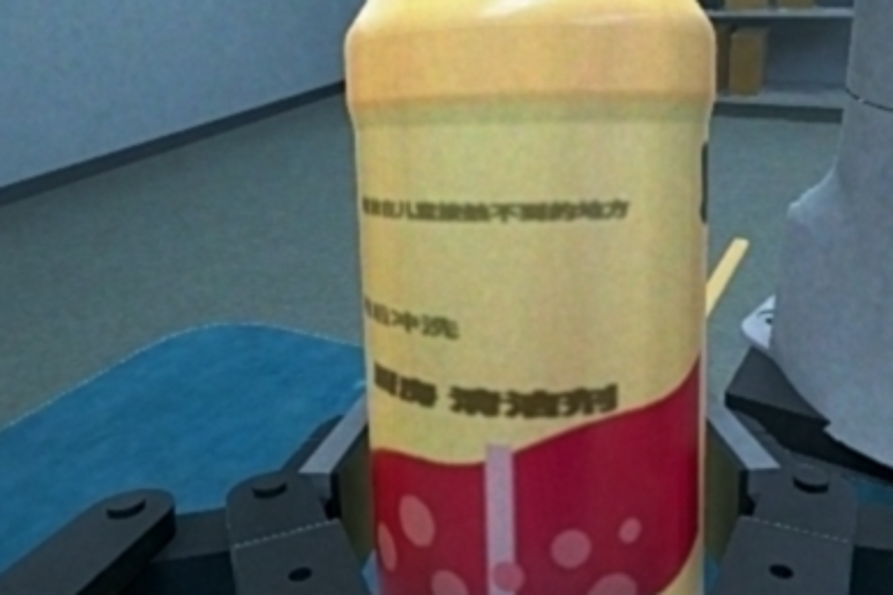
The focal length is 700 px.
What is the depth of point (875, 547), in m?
0.095
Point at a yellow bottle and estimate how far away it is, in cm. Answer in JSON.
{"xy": [522, 280], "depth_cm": 9.3}
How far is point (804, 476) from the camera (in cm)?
10.1
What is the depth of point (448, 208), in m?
0.094
